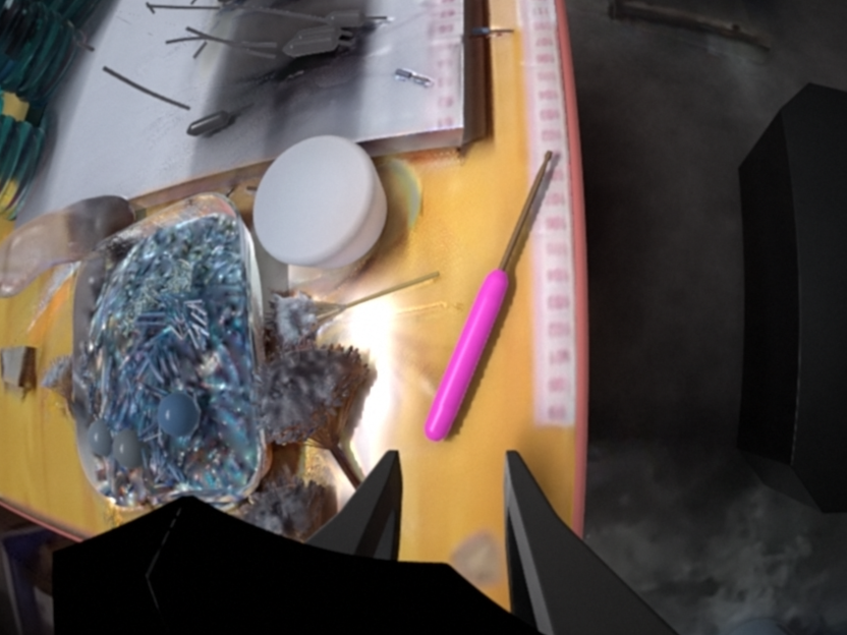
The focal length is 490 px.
1. What's the spacing between the jaw tips and the small gray block at x=13, y=368 in millimeters? Just the number.
315
2. Determine if the end effector, advanced 90 mm along its pointing direction, would still be short of pixel x=240, y=81.
yep
3. Tell the distance of the fingers tips to pixel x=225, y=93. (in millimeters) Just the number.
212
4. the depth at pixel x=344, y=460 in millimeters? Just the number.
183
5. I need to line up with pixel x=344, y=460. How far sideways in millimeters? Just the number. Positive means left.
44
